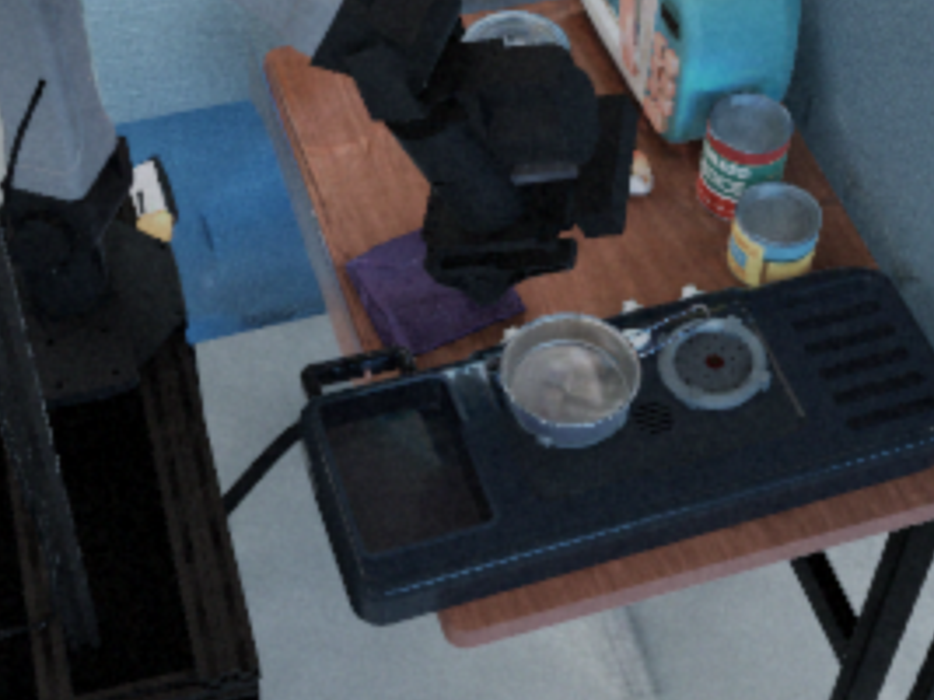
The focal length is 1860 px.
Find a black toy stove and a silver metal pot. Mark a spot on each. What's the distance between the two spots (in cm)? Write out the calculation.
Black toy stove: pixel (407, 442), depth ≈ 131.0 cm
Silver metal pot: pixel (599, 383), depth ≈ 130.9 cm
Gap across the image ≈ 14.2 cm
Depth gap = 131.0 - 130.9 = 0.1 cm
Straight-line distance = sqrt(gap across the image^2 + depth gap^2) = sqrt(14.2^2 + 0.1^2) = 14.2 cm
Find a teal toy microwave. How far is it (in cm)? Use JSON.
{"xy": [690, 15], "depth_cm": 143.4}
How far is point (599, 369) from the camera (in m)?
1.317
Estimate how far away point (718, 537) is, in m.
1.294
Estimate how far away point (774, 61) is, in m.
1.484
